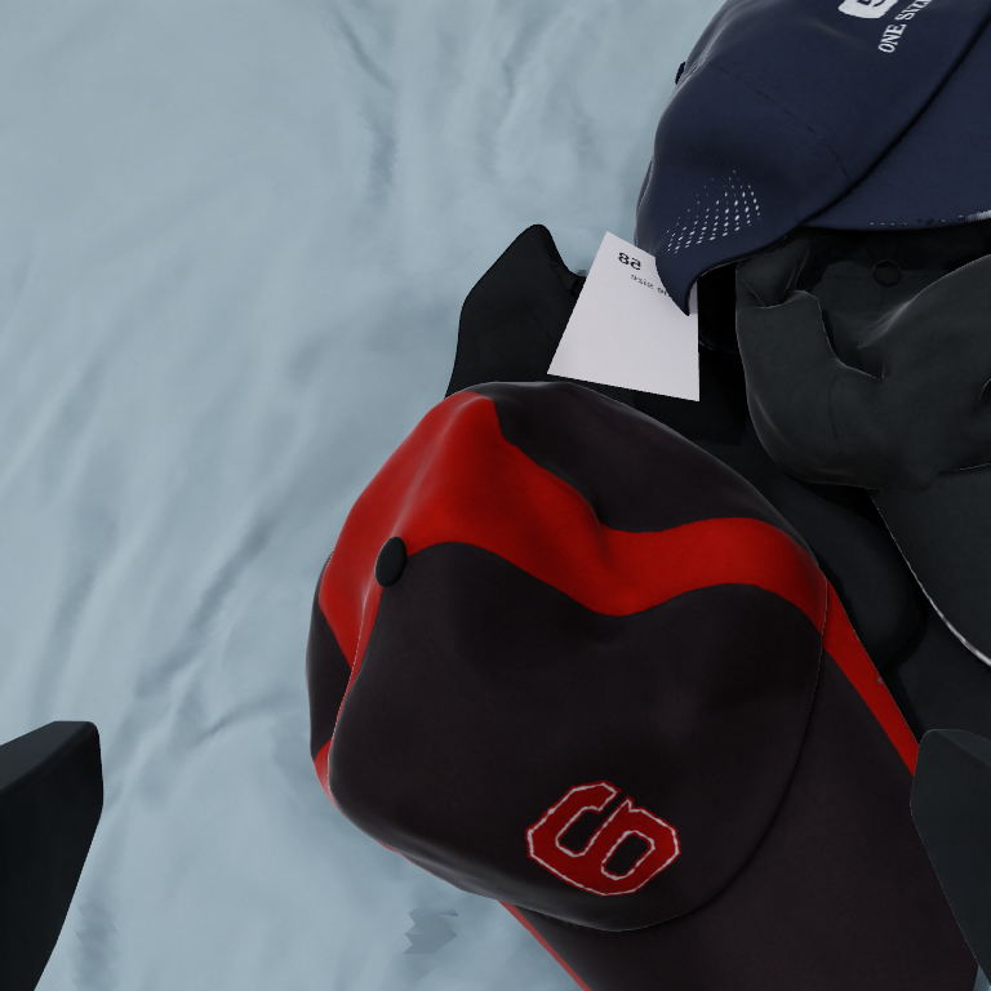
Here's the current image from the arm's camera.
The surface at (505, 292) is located 37.8 centimetres from the end effector's fingertips.
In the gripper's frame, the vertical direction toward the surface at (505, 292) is up.
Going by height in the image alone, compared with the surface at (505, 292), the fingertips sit lower.
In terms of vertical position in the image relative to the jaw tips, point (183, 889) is further down.
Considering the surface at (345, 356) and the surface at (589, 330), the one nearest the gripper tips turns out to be the surface at (589, 330).
